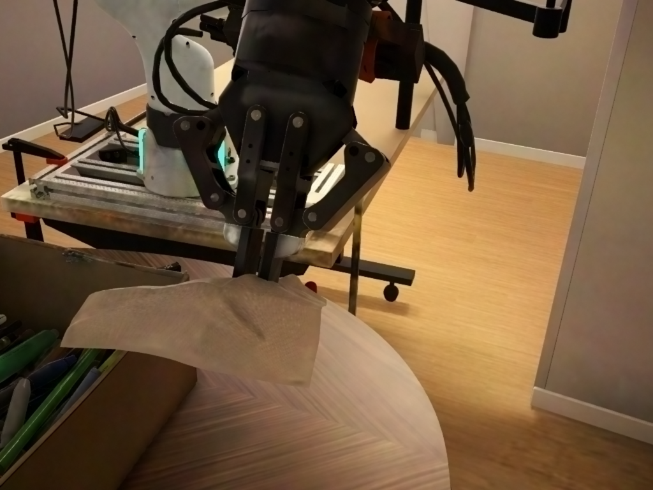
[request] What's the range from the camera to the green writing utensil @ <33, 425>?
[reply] 493 millimeters.
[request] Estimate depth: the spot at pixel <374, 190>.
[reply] 1453 millimeters.
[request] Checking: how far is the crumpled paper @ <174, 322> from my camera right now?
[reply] 384 millimeters.
